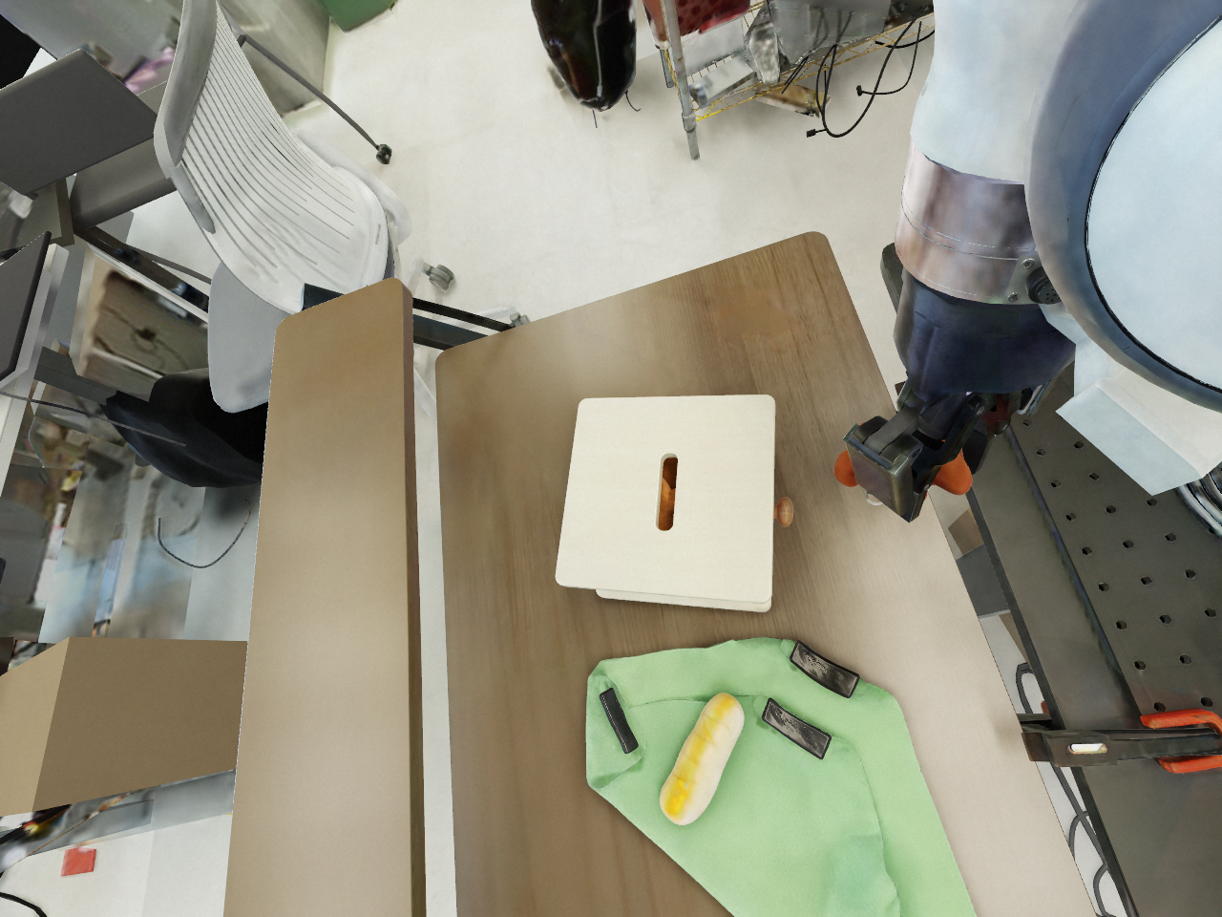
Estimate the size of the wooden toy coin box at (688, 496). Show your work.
Physical span ≈ 17.1 cm
Endpoints: (567, 485), (793, 506)
Span in the image = √((793 − 567)² + (506 − 485)²) = 227 px
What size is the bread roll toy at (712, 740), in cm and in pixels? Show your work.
Physical span ≈ 9.9 cm
Endpoints: (672, 821), (734, 697)
Span in the image = √((734 − 672)² + (821 − 697)²) = 139 px
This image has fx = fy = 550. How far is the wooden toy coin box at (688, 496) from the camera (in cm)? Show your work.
Distance from the camera = focal length × physical span ÷ span in the image = 550 × 17.1 ÷ 227 = 41.4 cm
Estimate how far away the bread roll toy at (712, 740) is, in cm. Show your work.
Distance from the camera = focal length × physical span ÷ span in the image = 550 × 9.9 ÷ 139 = 39.2 cm
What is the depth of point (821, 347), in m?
0.513
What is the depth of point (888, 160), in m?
1.383
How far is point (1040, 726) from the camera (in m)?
0.392
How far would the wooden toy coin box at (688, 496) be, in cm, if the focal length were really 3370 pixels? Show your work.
Distance from the camera = focal length × physical span ÷ span in the image = 3370 × 17.1 ÷ 227 = 253.9 cm
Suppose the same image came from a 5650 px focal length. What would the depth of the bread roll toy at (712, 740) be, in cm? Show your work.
Distance from the camera = focal length × physical span ÷ span in the image = 5650 × 9.9 ÷ 139 = 402.4 cm
